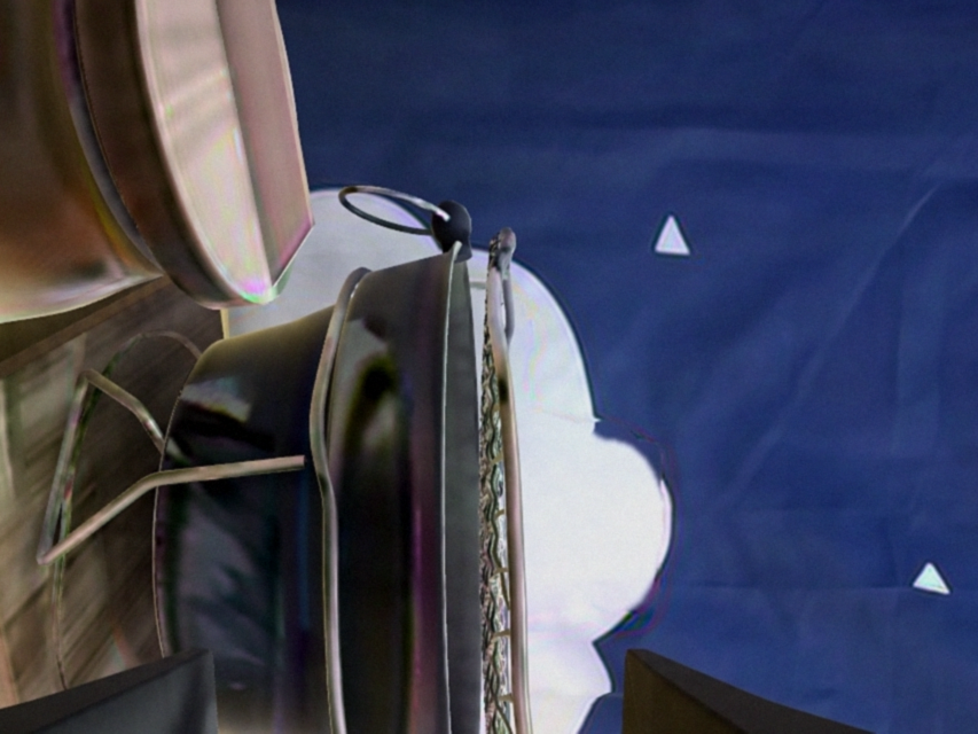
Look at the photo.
1. Compute the up-down displacement of the surface at x=407, y=346 from the gripper's pointing axis in the gripper's frame. Give it in cm.
up by 0.9 cm
2. How far does the hand have to reach forward to get level with the small black grill stove at x=337, y=553, in cm?
14.6 cm
3. The surface at x=303, y=240: offset from the fingertips, in the hand frame, in cm?
left by 3.1 cm, up by 4.9 cm, forward by 10.5 cm
